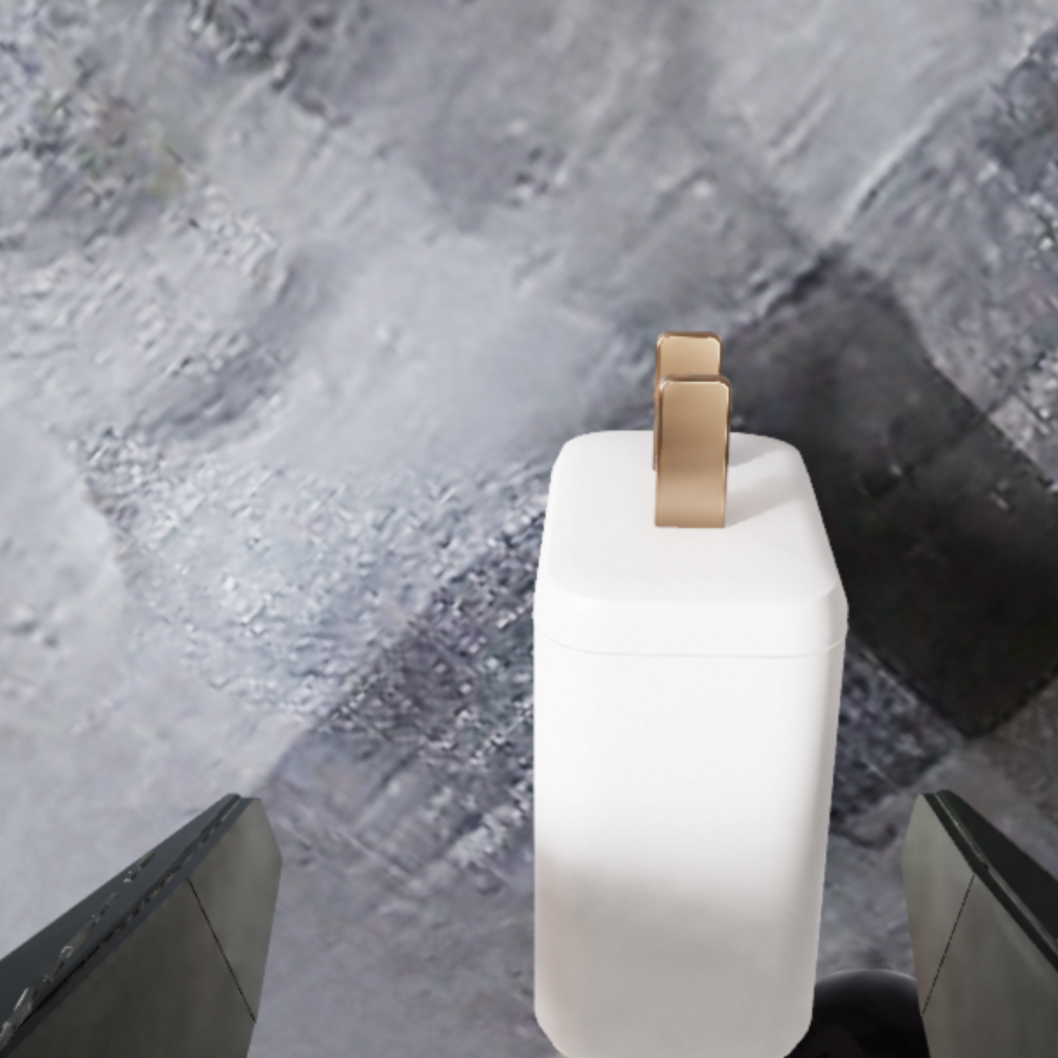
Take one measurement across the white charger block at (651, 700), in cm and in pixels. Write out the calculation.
True size ≈ 2.5 cm
Opposite edges: (535, 700), (839, 700)
Size in pixels = 839 - 535 = 304 px
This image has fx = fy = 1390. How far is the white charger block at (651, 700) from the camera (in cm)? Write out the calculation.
Depth = focal length * true size / size in pixels = 1390 * 2.5 / 304 = 11.4 cm
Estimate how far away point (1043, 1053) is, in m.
0.087
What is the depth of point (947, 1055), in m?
0.110
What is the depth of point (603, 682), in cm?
11.2
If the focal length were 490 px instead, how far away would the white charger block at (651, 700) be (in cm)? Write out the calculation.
Depth = focal length * true size / size in pixels = 490 * 2.5 / 304 = 4.0 cm
